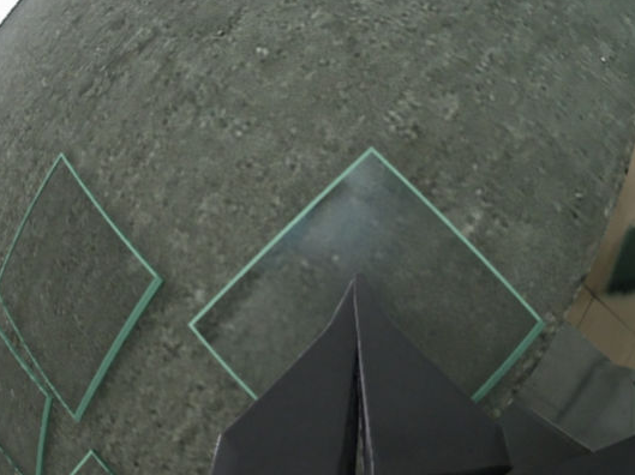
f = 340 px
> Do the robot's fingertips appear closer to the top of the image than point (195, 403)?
Yes.
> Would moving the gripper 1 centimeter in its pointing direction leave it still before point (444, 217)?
yes
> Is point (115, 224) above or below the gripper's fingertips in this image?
In the image, point (115, 224) is above the gripper's fingertips.
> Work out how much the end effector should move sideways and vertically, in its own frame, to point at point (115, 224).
Move the gripper 10.8 centimeters left and 1.2 centimeters up.
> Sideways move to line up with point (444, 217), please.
Just about 3.2 centimeters right.
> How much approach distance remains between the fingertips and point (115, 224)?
I'd say 1.9 centimeters.
